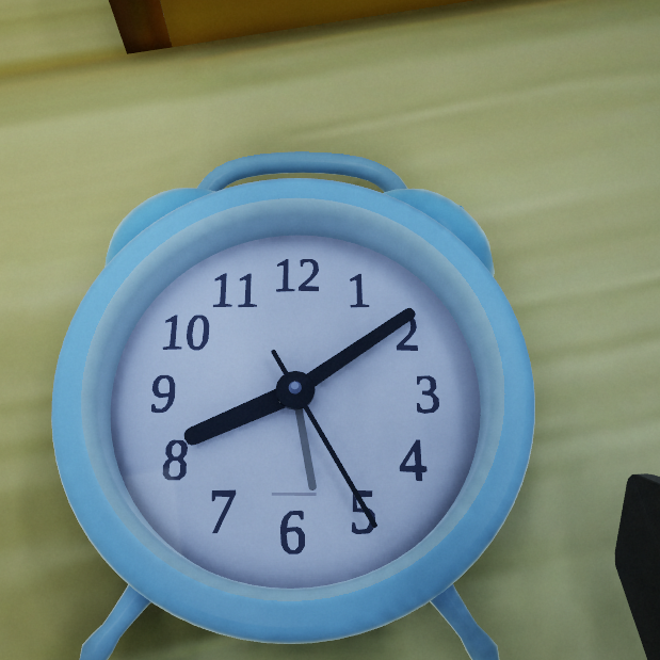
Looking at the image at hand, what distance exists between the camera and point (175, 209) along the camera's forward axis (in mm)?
136

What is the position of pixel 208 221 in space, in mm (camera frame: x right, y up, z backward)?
(-24, 21, -135)

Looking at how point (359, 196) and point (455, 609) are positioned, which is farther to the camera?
point (359, 196)

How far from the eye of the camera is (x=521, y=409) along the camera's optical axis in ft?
0.393

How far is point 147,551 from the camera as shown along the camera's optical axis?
4.33 inches

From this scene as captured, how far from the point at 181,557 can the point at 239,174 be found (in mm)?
92

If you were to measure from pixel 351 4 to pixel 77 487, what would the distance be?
6.20 inches

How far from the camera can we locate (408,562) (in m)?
0.110

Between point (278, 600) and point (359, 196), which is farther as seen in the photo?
point (359, 196)

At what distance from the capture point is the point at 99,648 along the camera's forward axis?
0.357ft

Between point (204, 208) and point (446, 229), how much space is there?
0.155 ft

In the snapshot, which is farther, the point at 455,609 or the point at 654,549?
the point at 455,609

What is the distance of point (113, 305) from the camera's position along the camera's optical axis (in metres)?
0.127

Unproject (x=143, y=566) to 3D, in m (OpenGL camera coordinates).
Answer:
(-0.029, -0.037, -0.109)

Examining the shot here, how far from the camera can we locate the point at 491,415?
122 millimetres

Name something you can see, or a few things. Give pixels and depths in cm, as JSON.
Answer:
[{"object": "light blue round alarm clock", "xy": [290, 374], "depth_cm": 12.4}]

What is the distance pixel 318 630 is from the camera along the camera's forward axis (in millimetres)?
106
